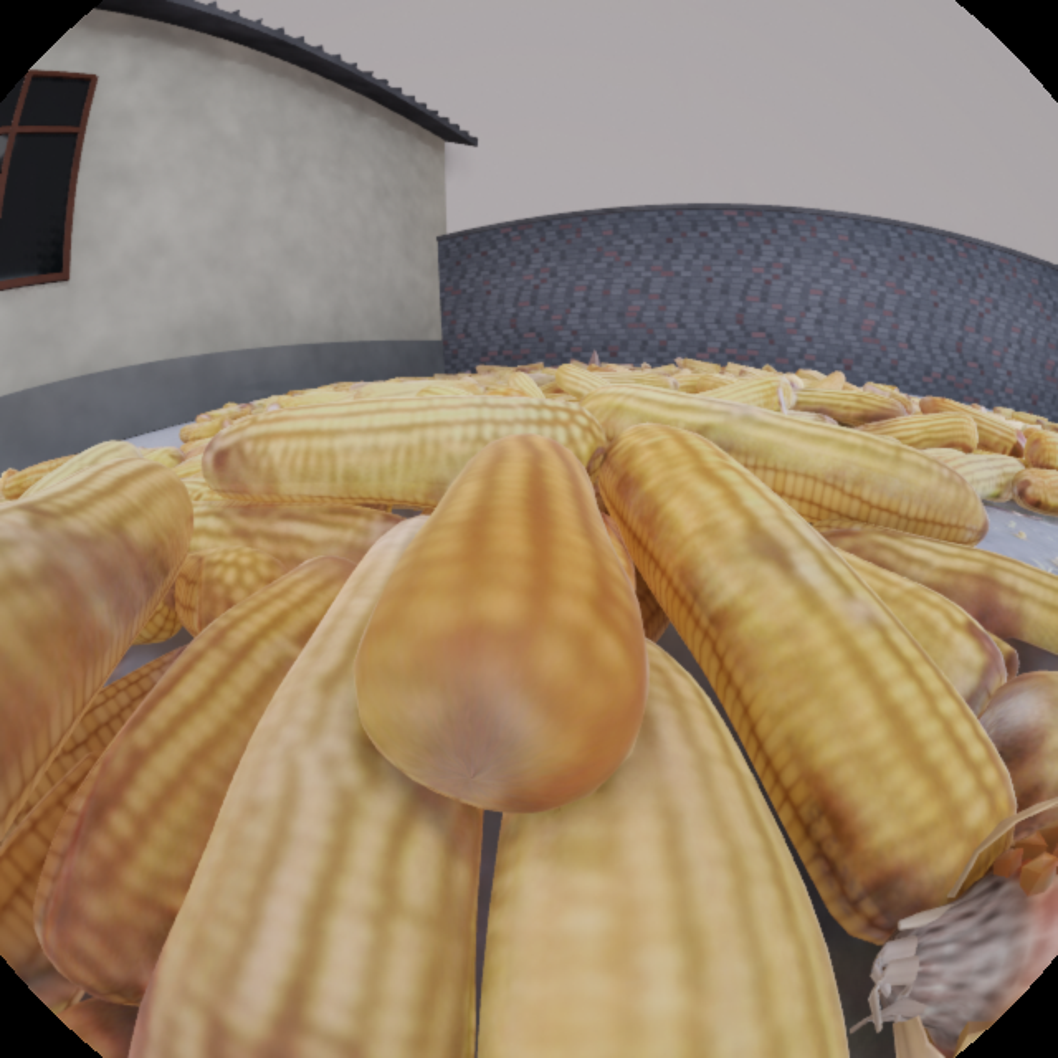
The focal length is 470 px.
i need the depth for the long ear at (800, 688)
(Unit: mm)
74 mm
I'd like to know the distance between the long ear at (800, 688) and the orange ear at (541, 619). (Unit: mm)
57 mm
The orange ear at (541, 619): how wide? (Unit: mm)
39 mm
